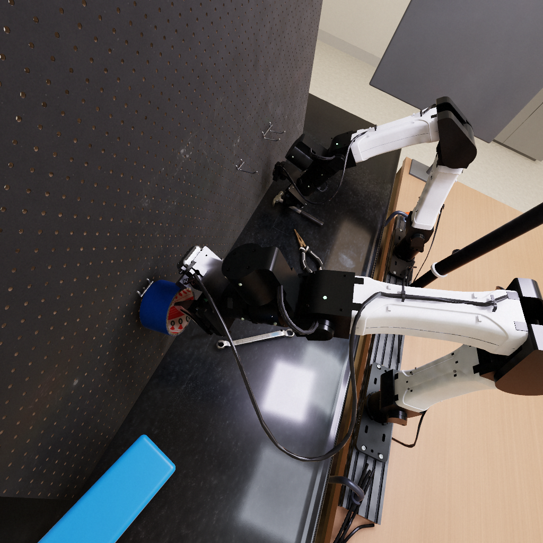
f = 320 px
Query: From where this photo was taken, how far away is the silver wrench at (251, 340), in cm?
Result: 71.4 cm
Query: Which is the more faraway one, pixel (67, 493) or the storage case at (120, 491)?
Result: pixel (67, 493)
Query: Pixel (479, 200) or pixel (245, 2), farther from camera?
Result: pixel (479, 200)
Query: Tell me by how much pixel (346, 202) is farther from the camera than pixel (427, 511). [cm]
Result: 41.8 cm
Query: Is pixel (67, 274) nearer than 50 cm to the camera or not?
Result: yes
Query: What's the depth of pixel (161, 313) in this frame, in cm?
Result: 47.7 cm
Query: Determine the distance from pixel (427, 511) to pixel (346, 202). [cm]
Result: 84.0 cm
